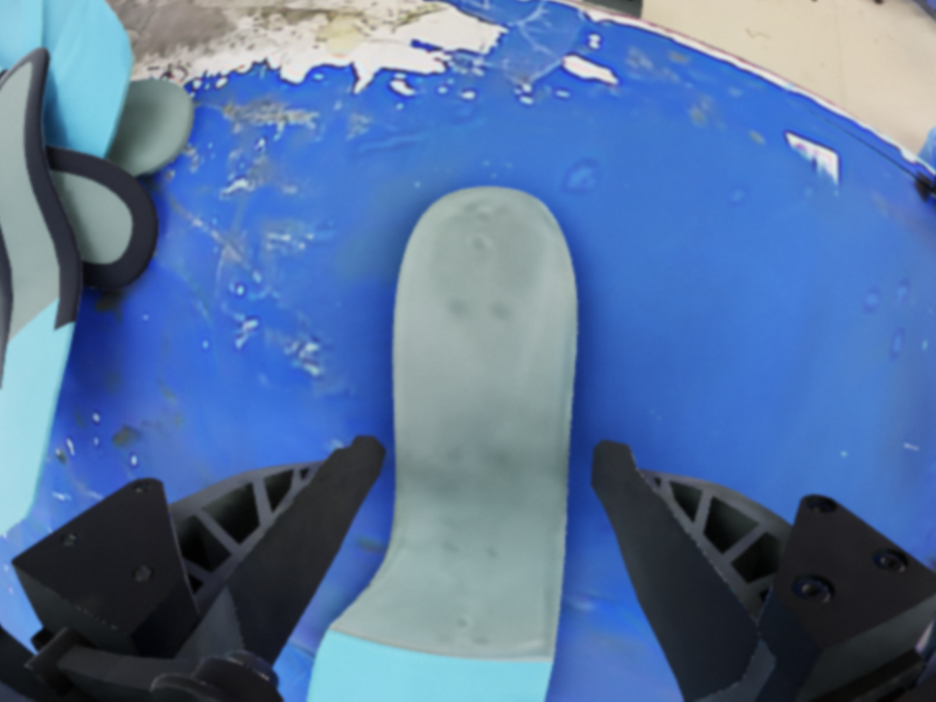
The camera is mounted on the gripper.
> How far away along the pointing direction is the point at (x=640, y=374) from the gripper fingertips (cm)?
approximately 1.4 cm
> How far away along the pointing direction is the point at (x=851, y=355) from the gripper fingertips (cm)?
approximately 0.8 cm
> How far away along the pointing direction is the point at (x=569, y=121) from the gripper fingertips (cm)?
approximately 3.3 cm
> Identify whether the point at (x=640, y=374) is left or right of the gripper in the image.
right
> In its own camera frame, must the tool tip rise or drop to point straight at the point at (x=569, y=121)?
up
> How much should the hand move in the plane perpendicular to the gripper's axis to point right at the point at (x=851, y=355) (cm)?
right: 13.9 cm, up: 2.3 cm
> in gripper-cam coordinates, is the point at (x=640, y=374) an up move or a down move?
up
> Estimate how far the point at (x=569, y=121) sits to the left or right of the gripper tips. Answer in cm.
right: 3.2 cm
